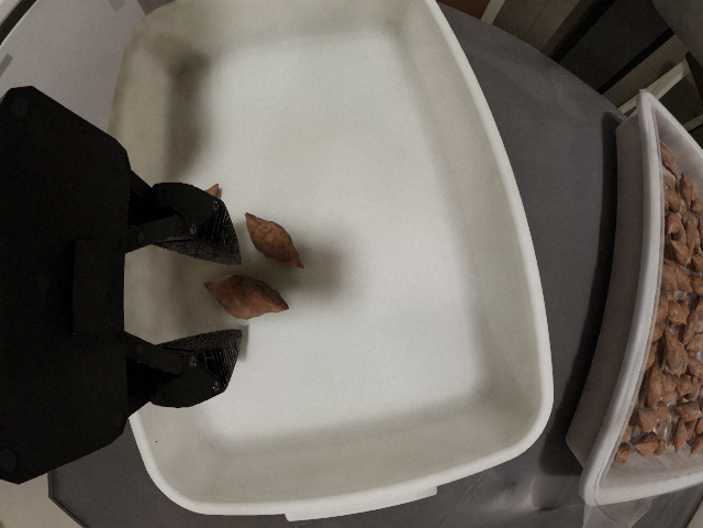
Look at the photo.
Checking the spot at (x=450, y=378) against the spot at (x=146, y=463), the farther from the camera turns out to be the spot at (x=450, y=378).
Measured from the camera, the spot at (x=445, y=157) is 222 millimeters away.
The scene depth at the spot at (x=555, y=463) is 215 millimeters.
The range from the camera to the spot at (x=350, y=347) is 218 millimeters.
The scene depth at the spot at (x=346, y=463) is 168 millimeters.
